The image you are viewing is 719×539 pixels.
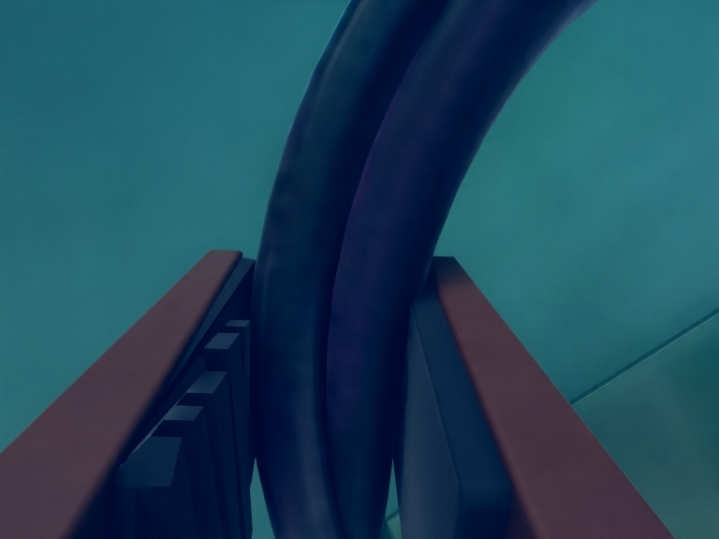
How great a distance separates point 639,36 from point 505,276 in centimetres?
7.8

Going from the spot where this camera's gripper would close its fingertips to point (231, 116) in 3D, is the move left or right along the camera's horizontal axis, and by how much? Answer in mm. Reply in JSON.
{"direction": "left", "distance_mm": 30}

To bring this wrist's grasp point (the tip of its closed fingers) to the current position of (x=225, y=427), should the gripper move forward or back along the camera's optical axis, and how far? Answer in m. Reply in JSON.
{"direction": "back", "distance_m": 0.026}

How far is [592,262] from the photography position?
0.134 m

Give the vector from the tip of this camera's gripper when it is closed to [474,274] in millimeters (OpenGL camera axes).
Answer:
(37, 9, -68)

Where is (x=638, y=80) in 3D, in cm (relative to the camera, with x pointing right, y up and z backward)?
(8.0, 5.4, -13.1)

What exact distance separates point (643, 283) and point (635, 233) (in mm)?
15

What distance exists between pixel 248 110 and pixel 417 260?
0.305 feet

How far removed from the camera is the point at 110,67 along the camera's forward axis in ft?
0.390

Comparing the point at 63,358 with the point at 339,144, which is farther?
the point at 63,358

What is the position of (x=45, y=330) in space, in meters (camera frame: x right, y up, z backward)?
(-0.085, -0.017, -0.123)

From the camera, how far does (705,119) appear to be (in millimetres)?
134

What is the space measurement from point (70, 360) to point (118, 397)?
0.368 feet

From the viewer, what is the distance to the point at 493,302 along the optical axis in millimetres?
133

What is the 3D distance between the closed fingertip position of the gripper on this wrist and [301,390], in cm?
1.6

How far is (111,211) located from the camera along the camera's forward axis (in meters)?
0.122

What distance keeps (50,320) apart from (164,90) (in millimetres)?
69

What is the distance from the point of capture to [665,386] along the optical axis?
138 mm

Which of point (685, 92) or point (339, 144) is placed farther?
point (685, 92)

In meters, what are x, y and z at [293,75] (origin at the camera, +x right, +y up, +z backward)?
(-0.018, 0.052, -0.123)

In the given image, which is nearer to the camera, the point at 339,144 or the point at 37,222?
the point at 339,144

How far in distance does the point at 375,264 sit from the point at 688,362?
5.37 inches

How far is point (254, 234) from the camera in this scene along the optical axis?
0.126 metres

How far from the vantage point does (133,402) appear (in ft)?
0.103

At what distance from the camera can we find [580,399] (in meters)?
0.136
